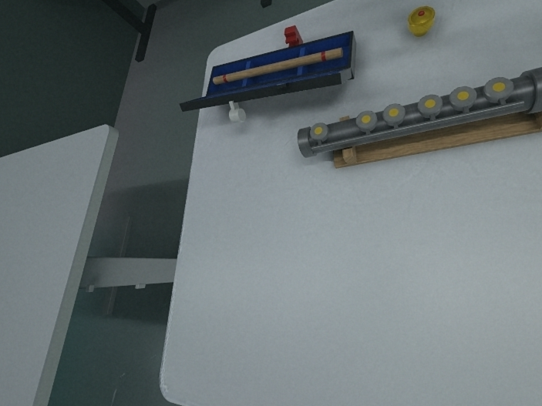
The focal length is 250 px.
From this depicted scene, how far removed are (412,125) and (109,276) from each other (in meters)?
0.760

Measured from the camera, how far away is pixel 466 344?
8.26 inches

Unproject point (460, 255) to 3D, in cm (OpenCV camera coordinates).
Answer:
(19.2, 5.1, 22.4)

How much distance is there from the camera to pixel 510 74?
22.8cm

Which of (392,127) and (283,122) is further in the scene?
(283,122)

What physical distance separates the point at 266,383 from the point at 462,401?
199 millimetres

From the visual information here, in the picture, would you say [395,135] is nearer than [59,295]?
Yes

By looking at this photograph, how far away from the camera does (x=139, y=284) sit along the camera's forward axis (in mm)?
760

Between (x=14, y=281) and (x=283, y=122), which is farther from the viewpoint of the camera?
(x=14, y=281)

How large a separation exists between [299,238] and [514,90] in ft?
0.870

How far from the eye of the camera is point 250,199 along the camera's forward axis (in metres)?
0.371

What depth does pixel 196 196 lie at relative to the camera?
1.409 feet

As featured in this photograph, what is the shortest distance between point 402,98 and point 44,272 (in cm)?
75.7

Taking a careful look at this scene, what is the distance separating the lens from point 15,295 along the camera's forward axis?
634mm

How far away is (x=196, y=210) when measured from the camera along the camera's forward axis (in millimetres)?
422

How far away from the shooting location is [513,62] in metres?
0.229

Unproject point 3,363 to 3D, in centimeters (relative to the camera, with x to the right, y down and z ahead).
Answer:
(-50.9, 30.9, 58.8)
